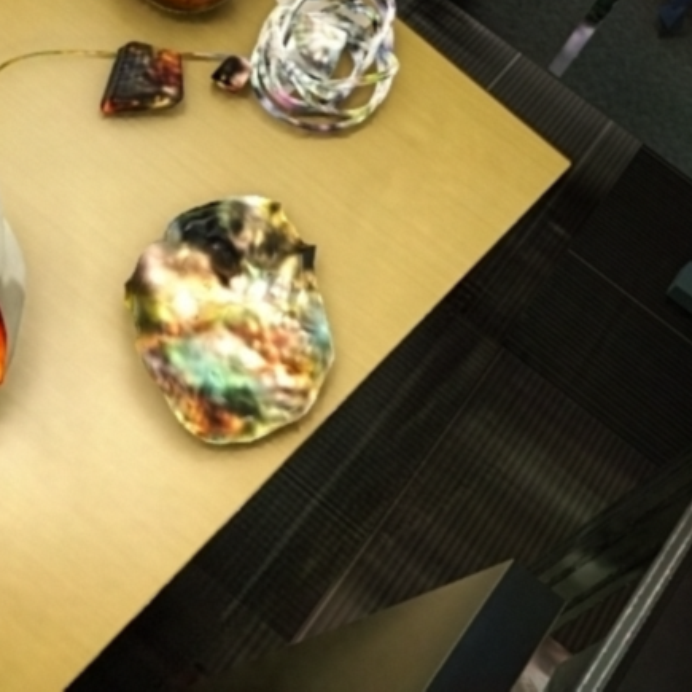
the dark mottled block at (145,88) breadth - 5 centimeters
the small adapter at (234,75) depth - 89 centimeters
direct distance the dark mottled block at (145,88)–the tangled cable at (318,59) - 14 centimeters
